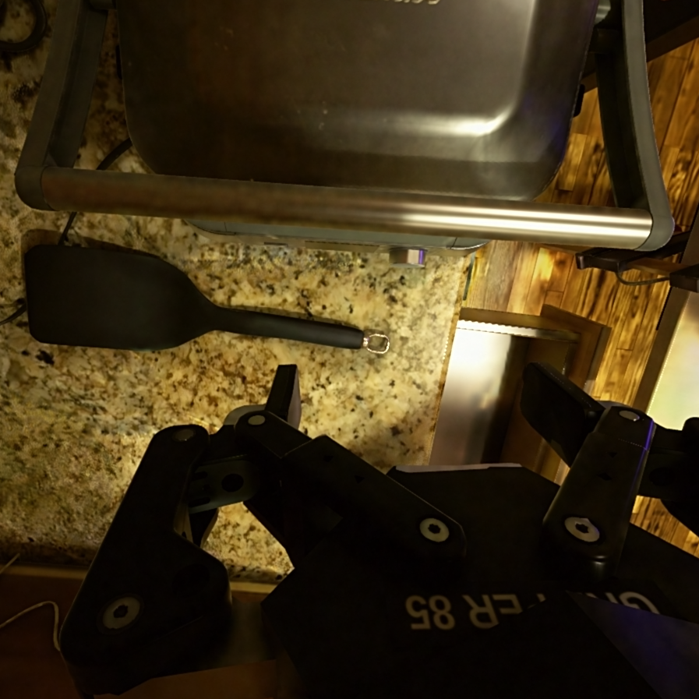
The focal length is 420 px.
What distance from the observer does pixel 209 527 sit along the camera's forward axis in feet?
0.356

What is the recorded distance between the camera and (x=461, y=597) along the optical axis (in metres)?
0.067

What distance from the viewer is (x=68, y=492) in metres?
0.464

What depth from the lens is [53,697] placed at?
0.363 meters

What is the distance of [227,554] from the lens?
501mm

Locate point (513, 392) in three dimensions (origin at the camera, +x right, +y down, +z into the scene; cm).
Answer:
(25.5, 6.5, 66.1)

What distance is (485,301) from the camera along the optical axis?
1.350 meters

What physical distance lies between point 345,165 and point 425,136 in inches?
1.96

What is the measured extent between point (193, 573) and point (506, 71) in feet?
0.913

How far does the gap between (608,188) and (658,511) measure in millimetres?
1219

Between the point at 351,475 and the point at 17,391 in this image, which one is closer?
the point at 351,475

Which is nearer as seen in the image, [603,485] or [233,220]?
[603,485]

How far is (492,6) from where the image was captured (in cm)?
22.2

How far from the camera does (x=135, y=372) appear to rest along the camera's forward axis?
0.427m

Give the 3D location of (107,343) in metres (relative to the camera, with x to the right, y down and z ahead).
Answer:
(-0.236, -0.007, 0.399)

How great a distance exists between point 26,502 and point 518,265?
1.313m

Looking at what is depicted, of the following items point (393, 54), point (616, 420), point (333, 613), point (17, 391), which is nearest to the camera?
point (333, 613)

